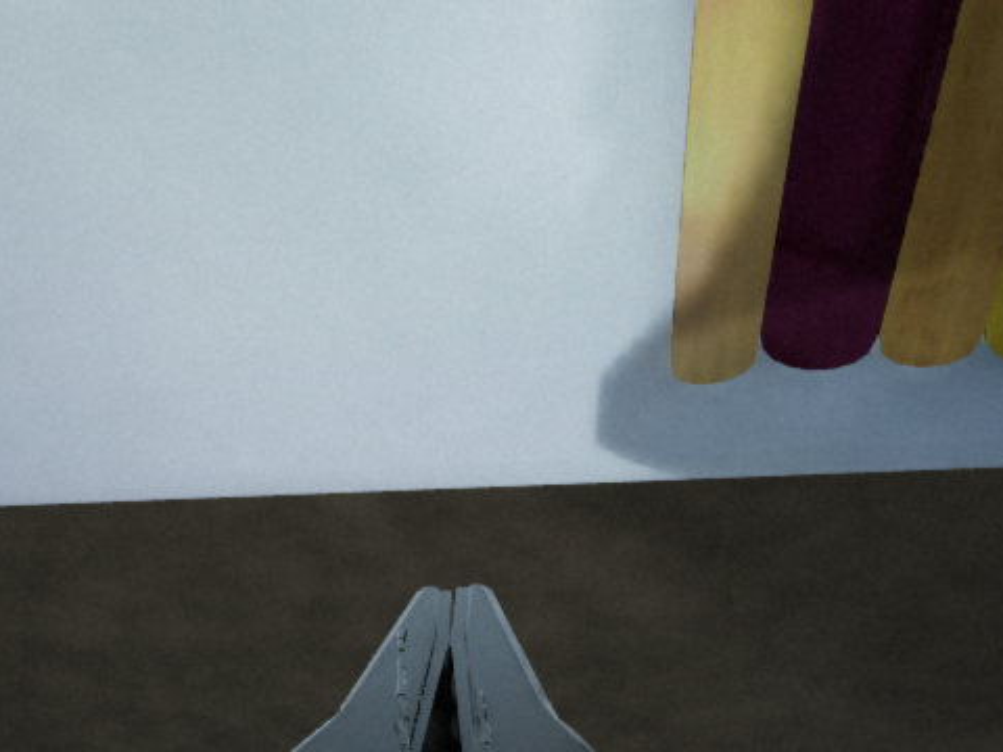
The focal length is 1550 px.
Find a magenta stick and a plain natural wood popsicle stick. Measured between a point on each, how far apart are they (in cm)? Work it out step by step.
Magenta stick: at (851, 147), depth: about 14.6 cm
Plain natural wood popsicle stick: at (972, 220), depth: about 15.2 cm
Offset across the image: about 1.5 cm
Depth offset = 15.2 - 14.6 = 0.6 cm
Distance = sqrt(offset across the image^2 + depth offset^2) = sqrt(1.5^2 + 0.6^2) = 1.6 cm
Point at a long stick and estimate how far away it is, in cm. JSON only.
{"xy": [742, 95], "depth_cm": 14.1}
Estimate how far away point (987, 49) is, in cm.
13.7
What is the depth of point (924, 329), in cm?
16.3
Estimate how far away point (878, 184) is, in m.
0.149
